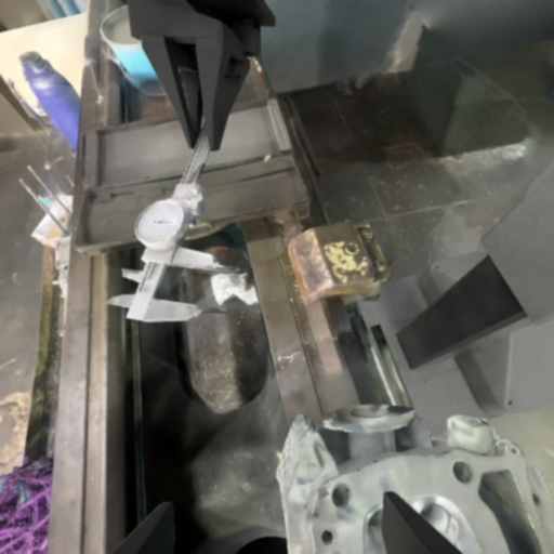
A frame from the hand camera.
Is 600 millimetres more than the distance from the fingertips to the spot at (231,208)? Yep
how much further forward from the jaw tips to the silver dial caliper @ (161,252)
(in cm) About 14.8 centimetres
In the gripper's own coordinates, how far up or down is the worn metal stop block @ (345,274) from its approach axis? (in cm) 2.9 centimetres up
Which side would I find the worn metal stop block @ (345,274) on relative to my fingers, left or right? Right
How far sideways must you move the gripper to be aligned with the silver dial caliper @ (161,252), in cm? 8.5 centimetres to the left
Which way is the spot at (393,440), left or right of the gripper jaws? Right
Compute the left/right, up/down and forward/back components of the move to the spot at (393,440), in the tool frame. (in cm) 9.1 centimetres to the right, 8.3 centimetres down, 13.7 centimetres forward
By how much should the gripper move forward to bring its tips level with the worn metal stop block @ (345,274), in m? About 0.261 metres
